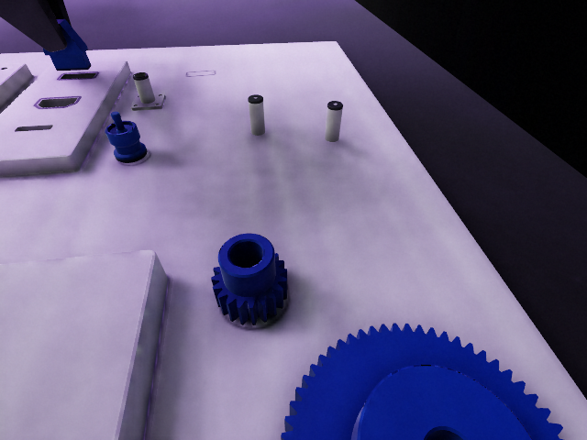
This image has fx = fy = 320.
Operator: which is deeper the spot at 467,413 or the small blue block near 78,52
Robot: The small blue block near 78,52
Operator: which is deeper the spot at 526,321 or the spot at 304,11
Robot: The spot at 304,11
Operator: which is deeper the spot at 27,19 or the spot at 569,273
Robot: The spot at 27,19
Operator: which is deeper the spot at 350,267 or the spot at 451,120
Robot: The spot at 451,120
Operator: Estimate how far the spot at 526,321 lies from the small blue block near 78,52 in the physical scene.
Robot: 25.4 centimetres
